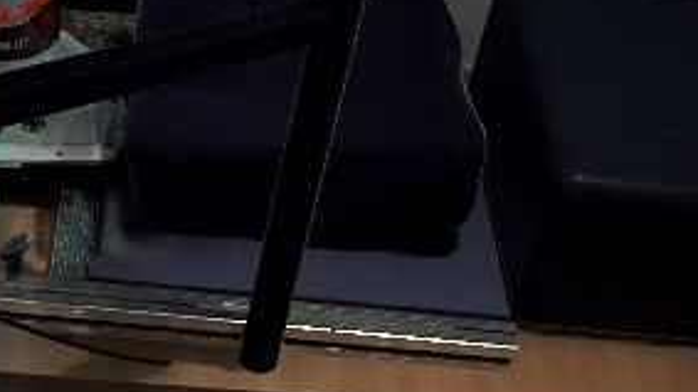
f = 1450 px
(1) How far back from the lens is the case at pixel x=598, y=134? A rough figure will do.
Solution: 5 ft
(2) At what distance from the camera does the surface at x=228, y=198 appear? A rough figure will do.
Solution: 5 ft
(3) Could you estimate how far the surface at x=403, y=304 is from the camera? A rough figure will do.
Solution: 5 ft
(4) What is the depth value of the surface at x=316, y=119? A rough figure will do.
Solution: 4 ft
